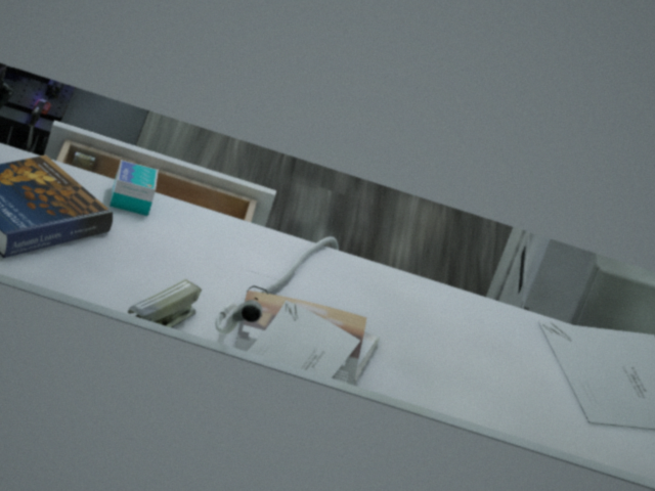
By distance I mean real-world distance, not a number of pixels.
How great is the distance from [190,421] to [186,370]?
0.097 metres

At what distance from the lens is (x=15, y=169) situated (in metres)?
4.610

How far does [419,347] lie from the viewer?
458.7cm

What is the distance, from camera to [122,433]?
169.07 inches

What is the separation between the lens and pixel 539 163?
13.033 ft

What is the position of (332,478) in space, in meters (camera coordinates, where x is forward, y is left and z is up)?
(4.291, -0.007, -0.378)

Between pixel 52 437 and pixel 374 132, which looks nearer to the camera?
pixel 374 132

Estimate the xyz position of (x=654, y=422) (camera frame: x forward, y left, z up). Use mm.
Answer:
(4598, -569, -309)

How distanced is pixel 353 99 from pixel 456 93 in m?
0.156

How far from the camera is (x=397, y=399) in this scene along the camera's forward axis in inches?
166.82

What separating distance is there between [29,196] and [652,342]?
1.175 metres

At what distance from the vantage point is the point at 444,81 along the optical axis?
12.876 feet

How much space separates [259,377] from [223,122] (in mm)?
455

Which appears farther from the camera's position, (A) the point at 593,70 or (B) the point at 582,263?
(B) the point at 582,263

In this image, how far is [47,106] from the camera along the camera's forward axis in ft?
16.824

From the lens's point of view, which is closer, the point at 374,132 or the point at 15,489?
the point at 374,132

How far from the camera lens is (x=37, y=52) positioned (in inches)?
156.59
